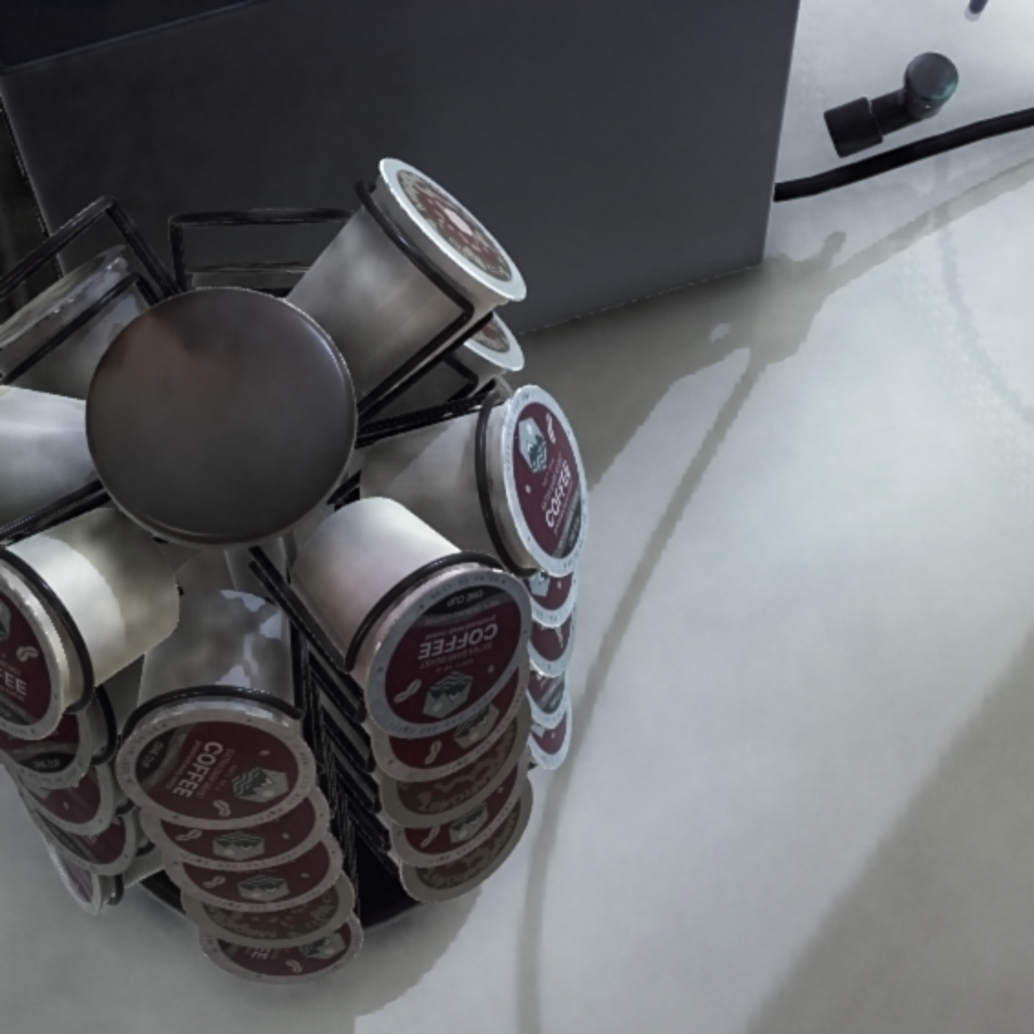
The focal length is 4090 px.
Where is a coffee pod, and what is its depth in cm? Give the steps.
Location: (243, 780)
Endpoints: (115, 762), (316, 762)
Size in the image = 316 - 115 = 201 px
True size: about 5.0 cm
Distance from the camera = focal length * true size / size in the image = 4090 * 5.0 / 201 = 101.7 cm
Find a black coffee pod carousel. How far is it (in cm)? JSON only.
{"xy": [263, 433], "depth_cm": 100.1}
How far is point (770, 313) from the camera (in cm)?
137.5
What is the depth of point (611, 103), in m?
1.193
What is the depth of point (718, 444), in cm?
136.1
